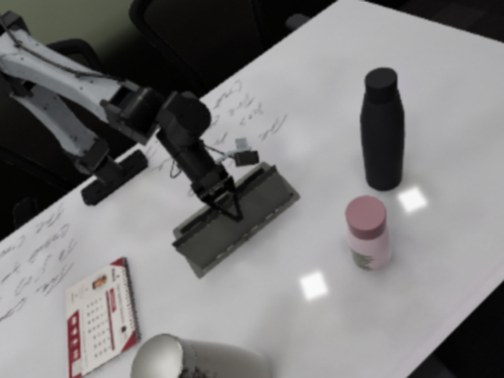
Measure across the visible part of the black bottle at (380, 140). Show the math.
Physical size ≈ 6.9 cm
Opposite edges: (361, 141), (404, 139)
Size in the image = √((404 - 361)² + (141 - 139)²) = 43 px
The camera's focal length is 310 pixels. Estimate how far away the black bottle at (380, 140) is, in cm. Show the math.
Distance = focal length × physical size / size in the image = 310 × 6.9 / 43 = 49.7 cm
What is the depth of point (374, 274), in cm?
55.9
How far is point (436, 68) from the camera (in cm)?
78.6
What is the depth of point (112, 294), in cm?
67.5
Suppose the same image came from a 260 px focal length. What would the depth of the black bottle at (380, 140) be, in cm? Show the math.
Distance = focal length × physical size / size in the image = 260 × 6.9 / 43 = 41.7 cm
